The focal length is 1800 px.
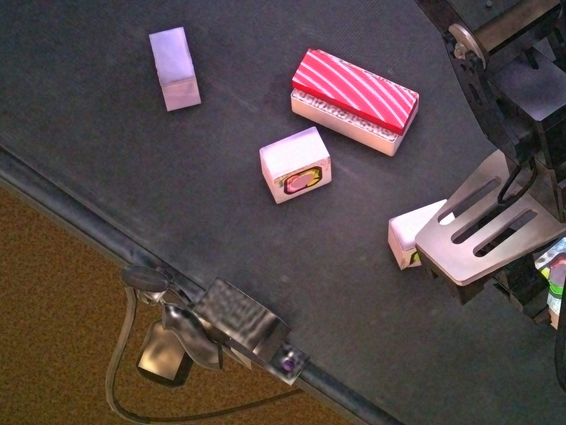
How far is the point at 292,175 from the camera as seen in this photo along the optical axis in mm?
1077

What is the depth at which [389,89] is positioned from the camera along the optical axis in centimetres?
109.7

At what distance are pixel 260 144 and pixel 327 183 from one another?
50 mm

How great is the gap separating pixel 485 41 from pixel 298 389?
3.076ft

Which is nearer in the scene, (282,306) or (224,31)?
(282,306)

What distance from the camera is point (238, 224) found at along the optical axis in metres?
1.102

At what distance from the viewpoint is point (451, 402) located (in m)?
1.055

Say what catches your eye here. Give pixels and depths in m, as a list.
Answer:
- white sushi slice (299, 174): 1.079 m

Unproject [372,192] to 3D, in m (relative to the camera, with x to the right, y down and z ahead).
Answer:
(0.055, -0.012, 1.107)

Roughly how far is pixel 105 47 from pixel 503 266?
0.339 metres

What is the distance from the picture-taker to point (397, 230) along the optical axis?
3.459 ft

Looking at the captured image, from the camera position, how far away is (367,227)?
109.8 centimetres

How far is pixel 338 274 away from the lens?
1088 millimetres

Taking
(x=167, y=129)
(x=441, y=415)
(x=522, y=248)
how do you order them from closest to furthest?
(x=522, y=248), (x=441, y=415), (x=167, y=129)

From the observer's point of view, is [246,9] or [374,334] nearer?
[374,334]

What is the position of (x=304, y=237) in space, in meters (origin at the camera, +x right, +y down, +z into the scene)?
(0.013, 0.016, 1.097)

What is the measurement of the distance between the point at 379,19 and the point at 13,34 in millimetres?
236

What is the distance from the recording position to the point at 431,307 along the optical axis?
107.7cm
